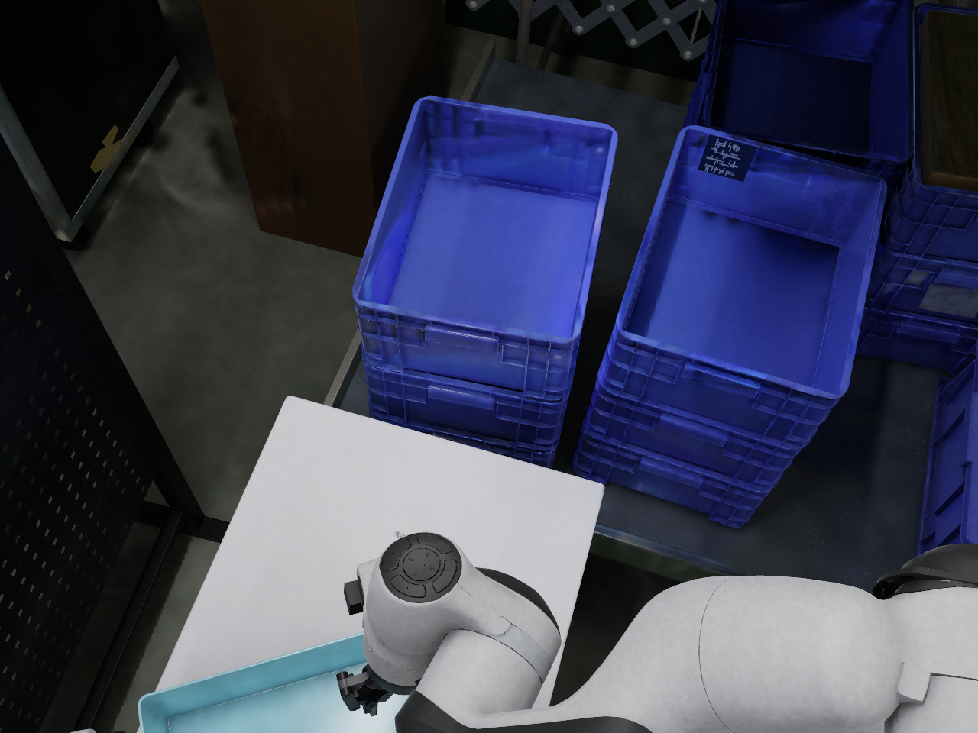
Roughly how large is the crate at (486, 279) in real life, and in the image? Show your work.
Real size ~ 43.3 cm
Opposite edges: (454, 377), (505, 107)
Size in pixels = sqrt((505 - 454)**2 + (377 - 107)**2) = 275 px
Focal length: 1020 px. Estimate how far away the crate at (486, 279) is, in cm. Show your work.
Depth = focal length * real size / size in pixels = 1020 * 43.3 / 275 = 160.6 cm
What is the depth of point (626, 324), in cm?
157.7
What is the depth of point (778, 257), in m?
1.664
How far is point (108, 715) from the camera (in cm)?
204.2
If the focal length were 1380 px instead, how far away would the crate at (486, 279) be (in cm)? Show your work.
Depth = focal length * real size / size in pixels = 1380 * 43.3 / 275 = 217.3 cm
